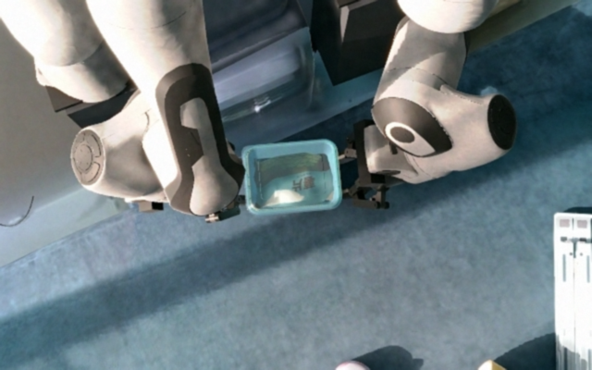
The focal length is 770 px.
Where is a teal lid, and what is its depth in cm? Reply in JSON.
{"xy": [266, 174], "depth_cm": 120.0}
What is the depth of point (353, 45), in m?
1.505
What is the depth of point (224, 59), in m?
1.336
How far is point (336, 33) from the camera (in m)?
1.484
